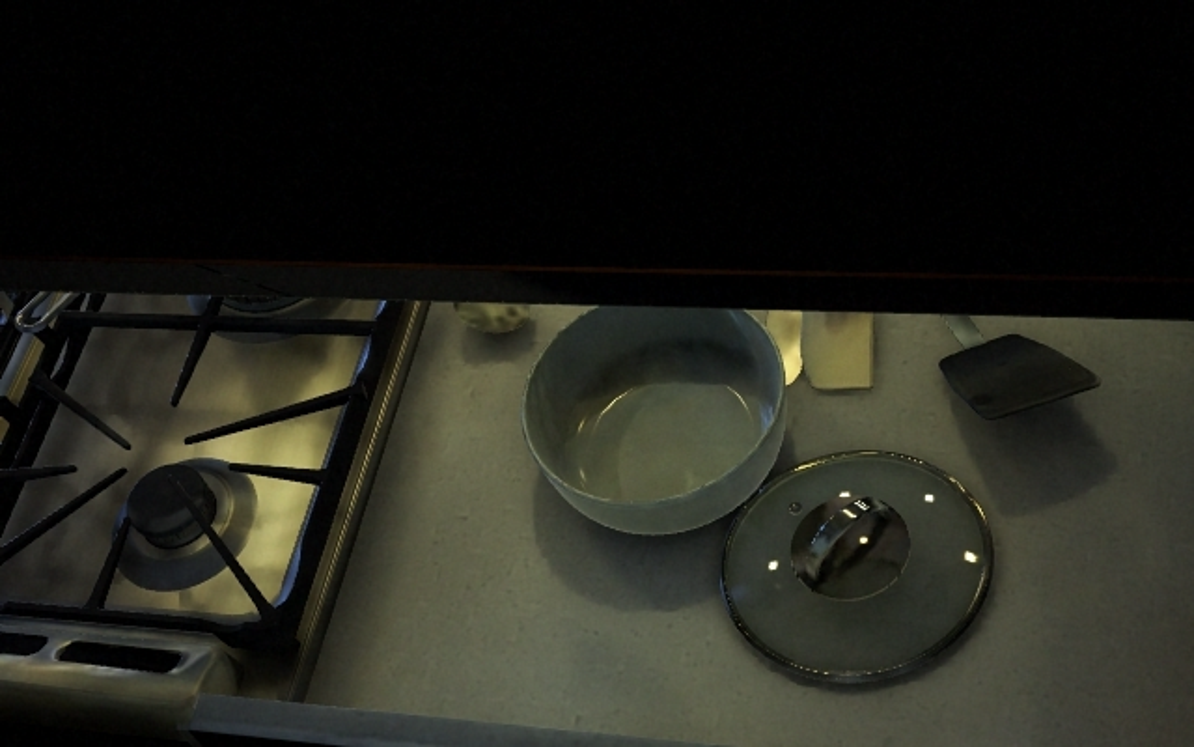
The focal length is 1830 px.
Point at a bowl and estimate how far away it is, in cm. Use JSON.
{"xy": [655, 445], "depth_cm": 126.9}
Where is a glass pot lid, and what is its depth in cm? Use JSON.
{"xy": [808, 581], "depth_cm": 115.1}
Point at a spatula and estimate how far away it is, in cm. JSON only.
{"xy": [972, 370], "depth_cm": 122.5}
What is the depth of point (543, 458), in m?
1.229
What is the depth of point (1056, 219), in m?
0.578
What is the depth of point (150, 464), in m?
1.409
